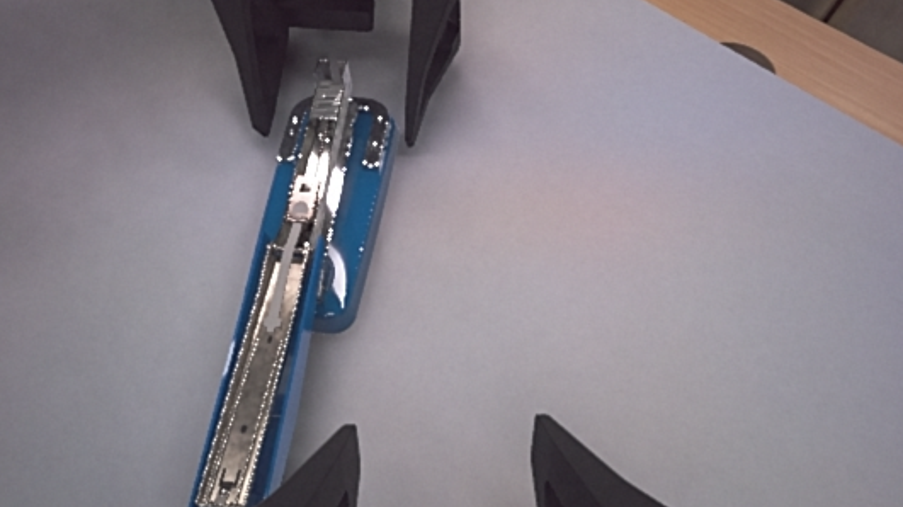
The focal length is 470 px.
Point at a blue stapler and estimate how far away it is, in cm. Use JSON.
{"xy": [286, 286], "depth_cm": 19.8}
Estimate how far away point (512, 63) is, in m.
0.292
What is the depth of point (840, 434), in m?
0.196
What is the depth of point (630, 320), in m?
0.219
